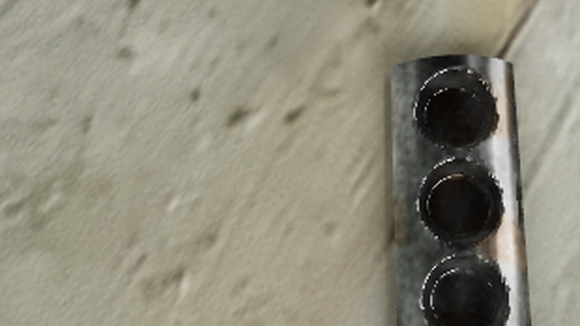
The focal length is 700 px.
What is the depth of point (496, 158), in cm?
17.2
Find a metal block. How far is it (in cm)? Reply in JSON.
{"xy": [464, 257], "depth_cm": 16.5}
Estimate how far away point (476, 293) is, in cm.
16.9
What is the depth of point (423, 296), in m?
0.165
